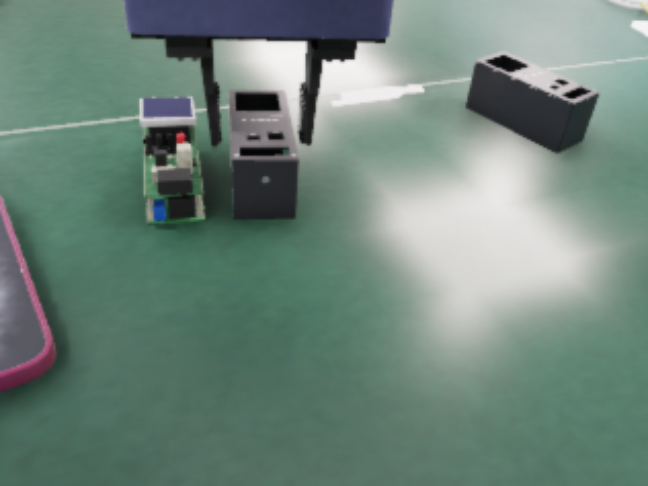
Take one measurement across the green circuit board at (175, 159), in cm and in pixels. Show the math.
Physical size ≈ 3.4 cm
Edges: (143, 162), (198, 158)
Apparent size = sqrt((198 - 143)^2 + (162 - 158)^2) = 55 px
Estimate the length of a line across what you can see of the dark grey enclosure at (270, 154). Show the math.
Physical size ≈ 3.9 cm
Edges: (230, 154), (296, 154)
Apparent size = 296 - 230 = 66 px
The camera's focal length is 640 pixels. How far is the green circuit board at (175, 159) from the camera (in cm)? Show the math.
Distance = focal length * physical size / apparent size = 640 * 3.4 / 55 = 39.6 cm
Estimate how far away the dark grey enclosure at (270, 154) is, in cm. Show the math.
Distance = focal length * physical size / apparent size = 640 * 3.9 / 66 = 37.8 cm
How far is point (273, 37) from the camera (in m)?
0.375
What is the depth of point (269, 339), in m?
0.326
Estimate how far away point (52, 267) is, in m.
0.353
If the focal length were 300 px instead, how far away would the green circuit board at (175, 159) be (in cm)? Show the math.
Distance = focal length * physical size / apparent size = 300 * 3.4 / 55 = 18.5 cm
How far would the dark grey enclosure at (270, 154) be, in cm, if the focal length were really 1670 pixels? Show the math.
Distance = focal length * physical size / apparent size = 1670 * 3.9 / 66 = 98.7 cm
